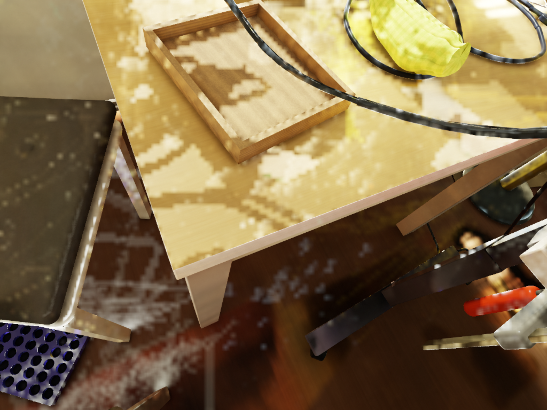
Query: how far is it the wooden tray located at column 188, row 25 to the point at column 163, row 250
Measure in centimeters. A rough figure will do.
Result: The straight-line distance between the wooden tray located at column 188, row 25 and the point at column 163, row 250 is 77 cm.
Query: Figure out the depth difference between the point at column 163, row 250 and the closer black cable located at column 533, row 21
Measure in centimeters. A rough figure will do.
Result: Along the optical axis, the point at column 163, row 250 is offset behind the black cable located at column 533, row 21 by 41 cm.
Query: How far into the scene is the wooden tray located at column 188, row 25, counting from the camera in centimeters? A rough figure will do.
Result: From the lens, the wooden tray located at column 188, row 25 is about 38 cm away.
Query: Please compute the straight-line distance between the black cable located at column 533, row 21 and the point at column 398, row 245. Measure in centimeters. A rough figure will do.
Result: Measured point to point, the black cable located at column 533, row 21 and the point at column 398, row 245 are 78 cm apart.
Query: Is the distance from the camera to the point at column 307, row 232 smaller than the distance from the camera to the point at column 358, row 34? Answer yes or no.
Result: no
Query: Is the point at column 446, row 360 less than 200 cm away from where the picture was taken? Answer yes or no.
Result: yes
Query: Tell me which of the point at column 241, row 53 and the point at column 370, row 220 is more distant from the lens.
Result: When the point at column 241, row 53 and the point at column 370, row 220 are compared by camera distance, the farther is the point at column 370, row 220.
